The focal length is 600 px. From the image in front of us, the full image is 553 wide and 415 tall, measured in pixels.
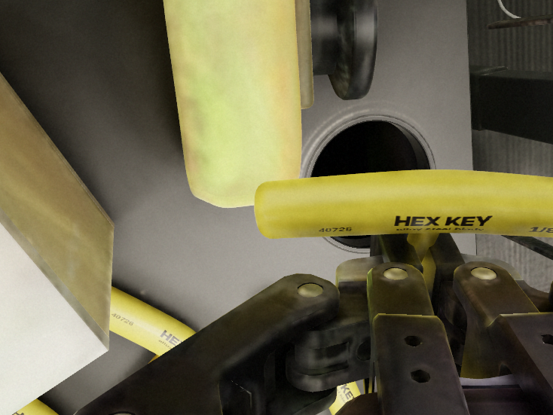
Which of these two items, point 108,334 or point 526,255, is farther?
point 526,255

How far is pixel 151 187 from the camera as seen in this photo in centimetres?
30.7

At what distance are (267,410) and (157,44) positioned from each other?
215mm

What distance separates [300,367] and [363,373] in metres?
0.013

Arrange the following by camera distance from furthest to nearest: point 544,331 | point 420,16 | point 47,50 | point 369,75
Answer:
1. point 420,16
2. point 47,50
3. point 369,75
4. point 544,331

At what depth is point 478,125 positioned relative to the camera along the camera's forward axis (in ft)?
2.750

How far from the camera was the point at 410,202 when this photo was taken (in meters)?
0.123

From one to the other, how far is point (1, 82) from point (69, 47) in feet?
0.113

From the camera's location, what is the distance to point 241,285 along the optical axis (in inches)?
13.06

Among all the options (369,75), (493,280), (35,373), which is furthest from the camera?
(369,75)

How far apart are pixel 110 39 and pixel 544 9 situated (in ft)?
3.496

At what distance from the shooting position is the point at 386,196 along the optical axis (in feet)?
0.406

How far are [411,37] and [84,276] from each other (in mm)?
211

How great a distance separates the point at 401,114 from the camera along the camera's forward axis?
12.93 inches

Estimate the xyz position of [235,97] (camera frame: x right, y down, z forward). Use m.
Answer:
(-0.015, -0.041, 0.227)

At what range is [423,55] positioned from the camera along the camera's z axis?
0.323 meters

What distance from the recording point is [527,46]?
45.04 inches

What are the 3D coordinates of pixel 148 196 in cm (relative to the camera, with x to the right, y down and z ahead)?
(-6.5, -0.5, 30.8)

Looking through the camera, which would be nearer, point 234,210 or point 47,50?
point 47,50

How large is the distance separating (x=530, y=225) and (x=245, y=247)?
21.4 cm

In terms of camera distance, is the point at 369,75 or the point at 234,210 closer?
the point at 369,75

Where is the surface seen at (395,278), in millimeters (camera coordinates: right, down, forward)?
(24, 15, 123)

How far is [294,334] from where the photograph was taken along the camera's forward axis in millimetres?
113
